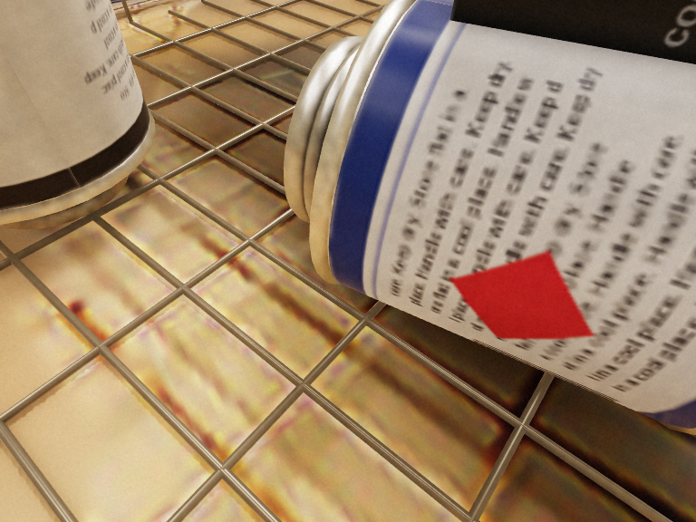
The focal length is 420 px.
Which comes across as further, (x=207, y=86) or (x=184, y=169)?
(x=207, y=86)

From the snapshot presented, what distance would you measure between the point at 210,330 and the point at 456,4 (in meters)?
0.088

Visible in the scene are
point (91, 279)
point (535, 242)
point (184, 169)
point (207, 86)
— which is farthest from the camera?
point (207, 86)

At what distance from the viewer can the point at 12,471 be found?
0.083 meters

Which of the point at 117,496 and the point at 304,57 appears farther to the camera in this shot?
the point at 304,57

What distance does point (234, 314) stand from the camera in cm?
10.9

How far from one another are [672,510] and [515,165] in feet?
0.261

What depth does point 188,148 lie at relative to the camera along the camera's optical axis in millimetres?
154

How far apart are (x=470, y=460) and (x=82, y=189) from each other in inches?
4.48

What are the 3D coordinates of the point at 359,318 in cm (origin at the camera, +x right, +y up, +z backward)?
(0.3, -1.5, -10.7)

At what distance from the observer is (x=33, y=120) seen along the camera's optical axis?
0.298ft

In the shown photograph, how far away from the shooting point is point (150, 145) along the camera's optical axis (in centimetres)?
12.4

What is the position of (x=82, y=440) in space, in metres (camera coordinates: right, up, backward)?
(-0.055, -0.038, -0.087)

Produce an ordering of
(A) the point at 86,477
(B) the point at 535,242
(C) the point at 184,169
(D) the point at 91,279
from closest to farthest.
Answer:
(B) the point at 535,242 → (A) the point at 86,477 → (D) the point at 91,279 → (C) the point at 184,169

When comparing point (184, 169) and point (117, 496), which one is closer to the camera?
point (117, 496)

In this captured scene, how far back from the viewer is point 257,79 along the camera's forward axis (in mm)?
185

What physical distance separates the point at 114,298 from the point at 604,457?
12.3 centimetres

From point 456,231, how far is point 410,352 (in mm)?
44

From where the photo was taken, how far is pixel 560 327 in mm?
67

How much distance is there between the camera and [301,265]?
12.0 centimetres

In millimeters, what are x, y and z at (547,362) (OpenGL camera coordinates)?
(36, -18, -76)

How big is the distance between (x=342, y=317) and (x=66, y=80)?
84 mm

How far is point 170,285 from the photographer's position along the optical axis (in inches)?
4.47
